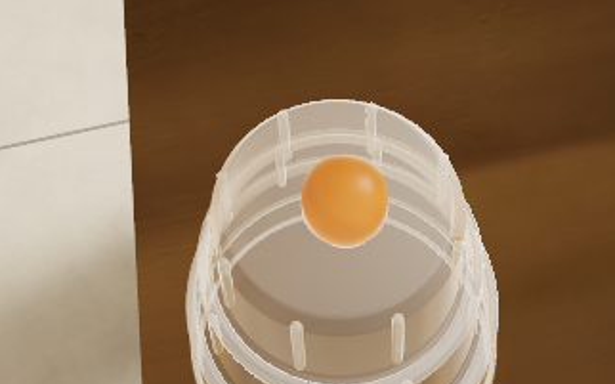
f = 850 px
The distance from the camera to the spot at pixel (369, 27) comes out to 19 centimetres.
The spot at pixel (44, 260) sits 96 centimetres from the camera.
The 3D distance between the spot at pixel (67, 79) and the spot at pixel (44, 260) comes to 24 centimetres.
